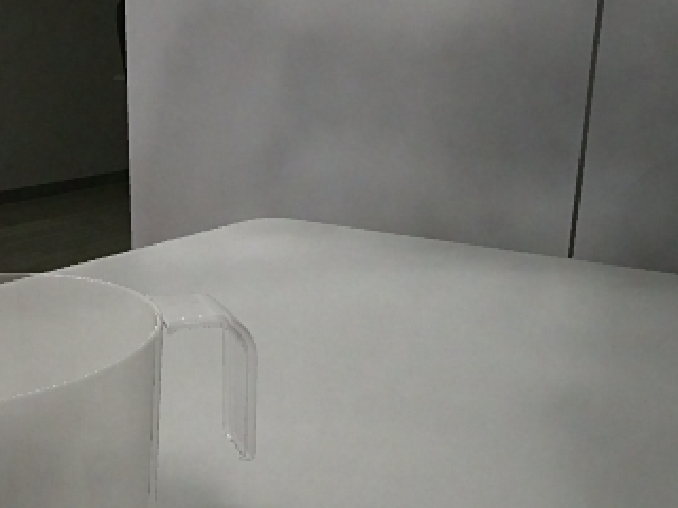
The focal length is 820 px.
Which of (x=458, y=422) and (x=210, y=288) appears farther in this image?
(x=210, y=288)

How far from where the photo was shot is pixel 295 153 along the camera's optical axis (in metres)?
0.614

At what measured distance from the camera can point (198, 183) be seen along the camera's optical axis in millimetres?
673

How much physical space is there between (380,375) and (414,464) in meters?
0.072

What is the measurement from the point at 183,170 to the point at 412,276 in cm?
28.1

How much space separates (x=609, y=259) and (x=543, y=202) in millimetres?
50

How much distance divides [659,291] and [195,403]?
27.1cm

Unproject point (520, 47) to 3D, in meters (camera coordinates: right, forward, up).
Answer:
(0.104, 0.514, 0.121)

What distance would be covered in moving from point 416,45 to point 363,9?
47 millimetres

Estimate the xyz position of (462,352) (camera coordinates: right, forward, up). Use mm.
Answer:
(51, 356, -42)

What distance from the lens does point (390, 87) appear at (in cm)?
56.4

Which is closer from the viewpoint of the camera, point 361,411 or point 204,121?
point 361,411

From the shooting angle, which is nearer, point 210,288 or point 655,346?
point 655,346

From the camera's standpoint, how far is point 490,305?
422 millimetres

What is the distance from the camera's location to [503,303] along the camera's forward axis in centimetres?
42.6

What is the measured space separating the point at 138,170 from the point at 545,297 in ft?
1.317

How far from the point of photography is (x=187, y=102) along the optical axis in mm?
665

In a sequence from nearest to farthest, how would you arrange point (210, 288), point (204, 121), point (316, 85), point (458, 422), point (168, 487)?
point (168, 487) → point (458, 422) → point (210, 288) → point (316, 85) → point (204, 121)

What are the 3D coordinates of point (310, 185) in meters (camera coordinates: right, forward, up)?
(-0.022, 0.612, 0.051)

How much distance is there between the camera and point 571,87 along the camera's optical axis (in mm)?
502

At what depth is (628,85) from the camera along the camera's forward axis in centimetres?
48.6

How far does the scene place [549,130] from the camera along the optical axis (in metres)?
0.512

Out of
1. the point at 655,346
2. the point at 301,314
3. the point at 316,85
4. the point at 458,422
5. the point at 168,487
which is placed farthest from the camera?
the point at 316,85
